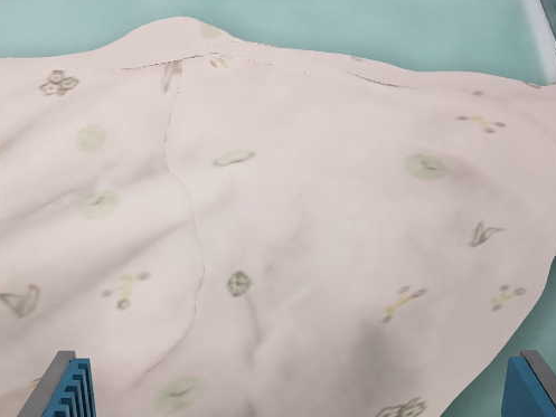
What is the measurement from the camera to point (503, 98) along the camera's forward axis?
0.817ft

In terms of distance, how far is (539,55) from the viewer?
278 mm

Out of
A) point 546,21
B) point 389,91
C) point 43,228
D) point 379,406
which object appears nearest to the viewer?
point 379,406

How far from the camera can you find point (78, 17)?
294 mm

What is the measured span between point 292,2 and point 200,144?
9.9 cm

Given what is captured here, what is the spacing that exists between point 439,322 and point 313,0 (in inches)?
6.64

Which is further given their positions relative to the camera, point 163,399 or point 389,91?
point 389,91

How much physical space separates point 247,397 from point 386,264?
6.0 centimetres

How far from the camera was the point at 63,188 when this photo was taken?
232 millimetres

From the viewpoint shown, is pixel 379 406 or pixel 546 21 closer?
pixel 379 406

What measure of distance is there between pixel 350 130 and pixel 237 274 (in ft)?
0.224

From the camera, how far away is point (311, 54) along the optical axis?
0.852 feet

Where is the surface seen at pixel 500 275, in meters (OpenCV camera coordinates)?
(0.068, 0.021, 0.204)

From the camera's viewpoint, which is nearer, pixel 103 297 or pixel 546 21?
pixel 103 297

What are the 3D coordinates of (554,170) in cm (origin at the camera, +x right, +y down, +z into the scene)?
(9.5, -1.3, 22.9)

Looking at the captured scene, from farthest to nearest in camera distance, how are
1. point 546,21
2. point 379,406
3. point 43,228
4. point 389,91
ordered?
point 546,21, point 389,91, point 43,228, point 379,406

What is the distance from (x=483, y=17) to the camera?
294 mm

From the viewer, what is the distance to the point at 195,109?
24.4 cm

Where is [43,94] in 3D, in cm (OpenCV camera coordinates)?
(-8.8, -4.3, 24.9)

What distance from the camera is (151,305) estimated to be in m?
0.201

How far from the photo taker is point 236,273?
0.211 metres

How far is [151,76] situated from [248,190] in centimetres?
6.7

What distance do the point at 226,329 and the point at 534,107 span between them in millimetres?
139
